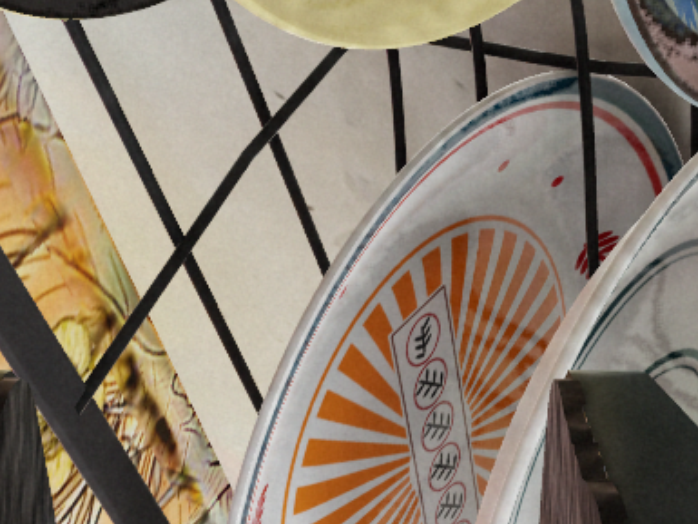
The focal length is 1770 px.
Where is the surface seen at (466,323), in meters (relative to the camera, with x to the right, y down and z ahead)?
(0.026, 0.014, 0.393)

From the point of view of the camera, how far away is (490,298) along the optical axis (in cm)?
39.8

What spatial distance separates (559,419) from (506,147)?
0.287 m

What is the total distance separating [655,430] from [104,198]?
490 millimetres

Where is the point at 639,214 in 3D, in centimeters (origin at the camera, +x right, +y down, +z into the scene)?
(7.0, -1.1, 42.6)

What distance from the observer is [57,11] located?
0.243 meters

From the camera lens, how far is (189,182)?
21.09 inches

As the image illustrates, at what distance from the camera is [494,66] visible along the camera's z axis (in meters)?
0.430

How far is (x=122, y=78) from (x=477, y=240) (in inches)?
6.30

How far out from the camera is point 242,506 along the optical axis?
1.044ft

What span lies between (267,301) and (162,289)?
21.3 centimetres

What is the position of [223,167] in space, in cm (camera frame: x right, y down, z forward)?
(-3.7, -2.8, 52.1)

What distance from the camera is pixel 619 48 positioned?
40.6 centimetres

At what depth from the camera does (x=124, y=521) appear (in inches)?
14.43

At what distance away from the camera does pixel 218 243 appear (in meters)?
0.557

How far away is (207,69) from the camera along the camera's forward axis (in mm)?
486

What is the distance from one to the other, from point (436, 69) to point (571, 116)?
6.7 cm

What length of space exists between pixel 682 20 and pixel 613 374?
0.324 ft
